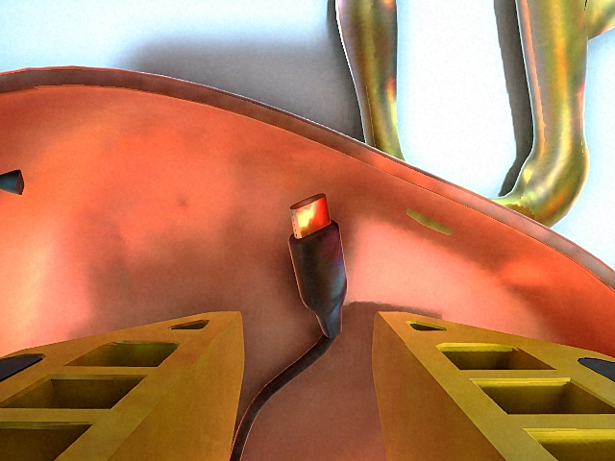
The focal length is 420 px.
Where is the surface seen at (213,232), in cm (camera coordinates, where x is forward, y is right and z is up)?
(8.9, -2.0, -0.1)

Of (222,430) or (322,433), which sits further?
(322,433)

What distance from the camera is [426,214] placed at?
8.0 centimetres

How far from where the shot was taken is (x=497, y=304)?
0.093 m

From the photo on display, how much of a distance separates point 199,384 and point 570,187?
0.072 m

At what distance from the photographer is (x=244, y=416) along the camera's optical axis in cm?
10.9

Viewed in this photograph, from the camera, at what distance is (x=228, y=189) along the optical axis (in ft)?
0.278

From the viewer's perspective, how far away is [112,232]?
90mm

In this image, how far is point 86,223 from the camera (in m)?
0.088

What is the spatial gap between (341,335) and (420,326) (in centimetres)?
3.2

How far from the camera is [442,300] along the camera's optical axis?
0.312ft

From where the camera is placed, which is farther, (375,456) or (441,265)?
(375,456)

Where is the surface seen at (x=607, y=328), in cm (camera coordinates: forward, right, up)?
(7.4, 5.4, -1.8)

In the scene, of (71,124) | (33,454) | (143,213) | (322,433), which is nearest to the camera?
(33,454)

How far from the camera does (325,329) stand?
92 millimetres

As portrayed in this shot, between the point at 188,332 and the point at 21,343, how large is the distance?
0.200 feet

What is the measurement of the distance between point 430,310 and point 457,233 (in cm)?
2.3

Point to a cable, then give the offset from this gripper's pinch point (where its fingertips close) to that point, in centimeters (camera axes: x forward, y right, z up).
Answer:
(329, 291), offset (0.3, 0.5, 0.8)
